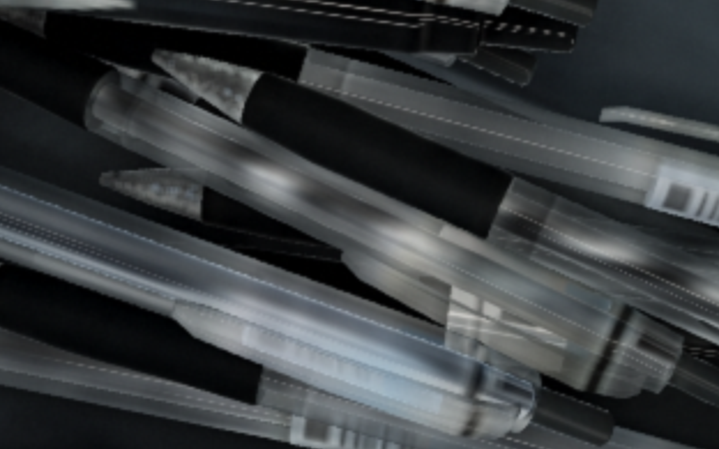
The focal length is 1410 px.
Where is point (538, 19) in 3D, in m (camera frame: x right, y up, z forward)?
(0.022, 0.025, 0.171)

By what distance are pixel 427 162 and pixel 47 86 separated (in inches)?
2.05

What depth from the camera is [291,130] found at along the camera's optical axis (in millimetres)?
179

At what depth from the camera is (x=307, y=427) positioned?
0.573 ft

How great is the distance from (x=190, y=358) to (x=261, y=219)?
0.026m

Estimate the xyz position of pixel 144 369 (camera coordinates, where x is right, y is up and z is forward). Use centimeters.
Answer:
(-2.6, -1.7, 17.1)

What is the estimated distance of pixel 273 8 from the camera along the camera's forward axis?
17.0 cm

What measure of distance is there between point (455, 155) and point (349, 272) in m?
0.020

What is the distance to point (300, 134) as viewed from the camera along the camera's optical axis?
178 mm

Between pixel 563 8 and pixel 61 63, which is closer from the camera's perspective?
pixel 563 8

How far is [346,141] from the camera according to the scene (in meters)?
0.177

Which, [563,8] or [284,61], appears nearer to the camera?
[563,8]

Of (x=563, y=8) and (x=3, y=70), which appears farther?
(x=3, y=70)

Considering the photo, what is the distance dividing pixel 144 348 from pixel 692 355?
6.7 centimetres

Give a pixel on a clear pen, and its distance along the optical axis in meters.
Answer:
(434, 378), 0.154 meters

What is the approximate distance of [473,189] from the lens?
17.4cm

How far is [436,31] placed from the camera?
17.0 centimetres

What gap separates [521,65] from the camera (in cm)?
17.8
